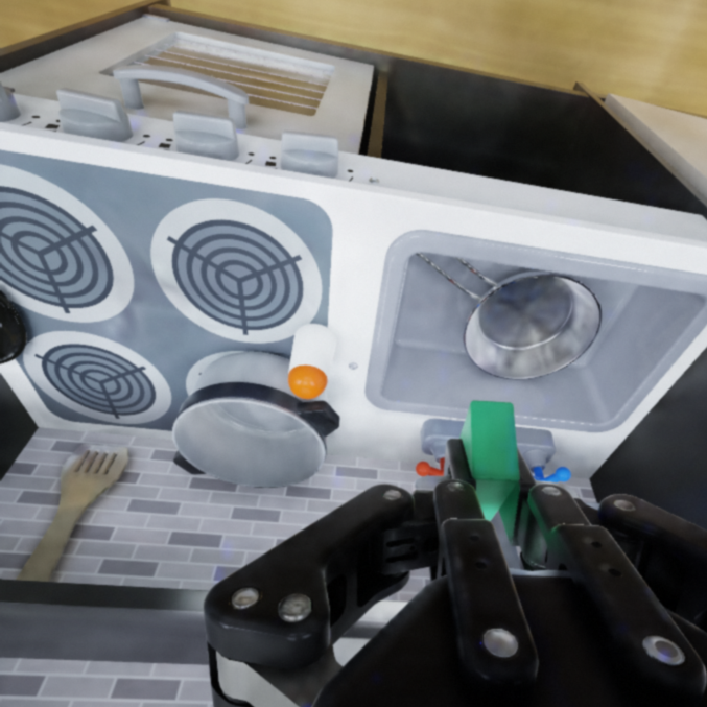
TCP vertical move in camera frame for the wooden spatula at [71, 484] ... Down.
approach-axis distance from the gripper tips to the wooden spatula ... 20.1 cm.
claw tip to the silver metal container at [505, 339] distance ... 30.1 cm.
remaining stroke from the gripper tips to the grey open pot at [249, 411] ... 24.2 cm.
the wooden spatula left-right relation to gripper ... Left.
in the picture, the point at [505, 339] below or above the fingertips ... Above.
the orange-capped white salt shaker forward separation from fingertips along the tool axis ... 14.7 cm.
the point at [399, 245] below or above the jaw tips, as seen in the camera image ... Above.
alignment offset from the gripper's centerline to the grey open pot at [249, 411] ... 17.7 cm left, 6.5 cm down.
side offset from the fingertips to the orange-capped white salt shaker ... 9.4 cm left.
